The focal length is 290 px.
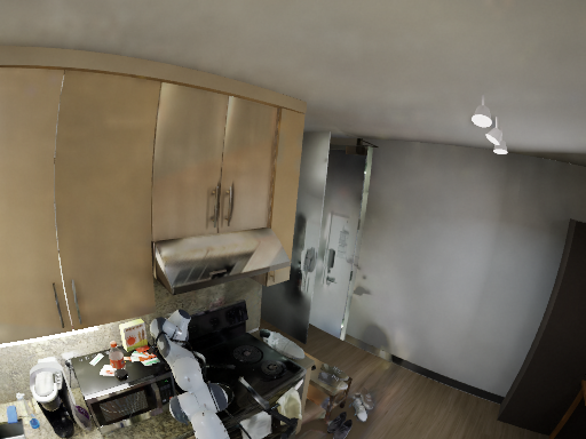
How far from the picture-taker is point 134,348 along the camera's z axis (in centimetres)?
129.4

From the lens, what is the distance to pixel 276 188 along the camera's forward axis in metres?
1.639

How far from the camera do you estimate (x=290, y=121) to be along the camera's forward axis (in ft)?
5.286

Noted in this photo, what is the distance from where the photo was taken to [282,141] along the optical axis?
1597mm

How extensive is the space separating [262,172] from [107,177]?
33.24 inches

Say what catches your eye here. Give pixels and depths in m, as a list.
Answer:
- cabinet door (100,223): 0.976 m
- black microwave (111,414): 0.947 m
- coffee maker (57,404): 0.801 m

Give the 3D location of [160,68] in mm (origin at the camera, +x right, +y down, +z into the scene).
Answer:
(-555, -636, 1000)

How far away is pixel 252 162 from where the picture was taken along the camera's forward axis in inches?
59.61

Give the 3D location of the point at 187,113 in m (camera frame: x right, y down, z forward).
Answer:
(-0.476, -0.476, 1.171)

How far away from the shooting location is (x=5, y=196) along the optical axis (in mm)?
655

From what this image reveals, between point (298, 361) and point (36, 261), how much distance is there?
168.9cm

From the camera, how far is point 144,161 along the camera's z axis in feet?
3.530

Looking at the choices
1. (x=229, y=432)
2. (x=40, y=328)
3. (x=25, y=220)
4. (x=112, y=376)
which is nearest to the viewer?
(x=25, y=220)

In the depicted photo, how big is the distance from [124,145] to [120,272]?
538mm

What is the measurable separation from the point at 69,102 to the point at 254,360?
1.758 m

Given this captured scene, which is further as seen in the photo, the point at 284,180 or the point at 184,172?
the point at 284,180

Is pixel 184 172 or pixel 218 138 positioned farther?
pixel 218 138

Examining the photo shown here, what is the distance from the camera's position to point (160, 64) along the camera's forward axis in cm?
99.6
